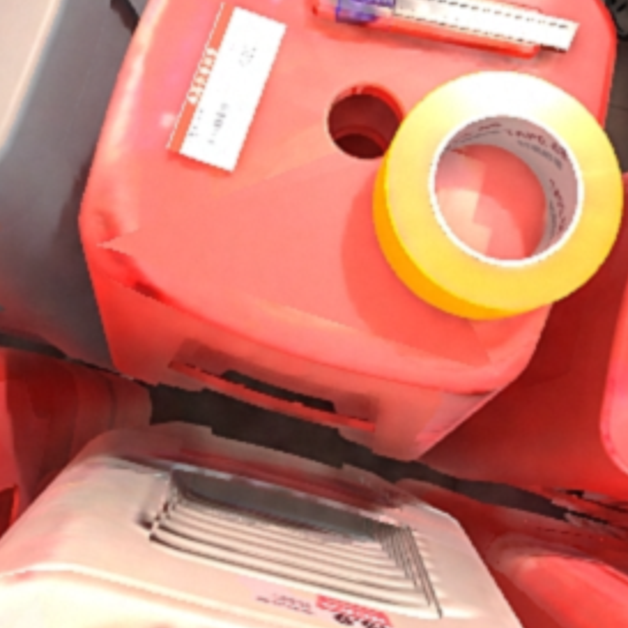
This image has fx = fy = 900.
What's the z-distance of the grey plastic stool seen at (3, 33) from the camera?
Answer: Along the camera's viewing axis, the grey plastic stool seen at (3, 33) is 55.3 cm out.
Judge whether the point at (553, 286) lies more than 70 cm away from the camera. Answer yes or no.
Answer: no
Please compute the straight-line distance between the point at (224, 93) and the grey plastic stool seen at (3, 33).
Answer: As the crow flies, the point at (224, 93) to the grey plastic stool seen at (3, 33) is 14.6 cm.
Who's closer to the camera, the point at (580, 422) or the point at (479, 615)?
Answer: From the camera's viewpoint, the closer of the point at (580, 422) and the point at (479, 615) is the point at (479, 615).
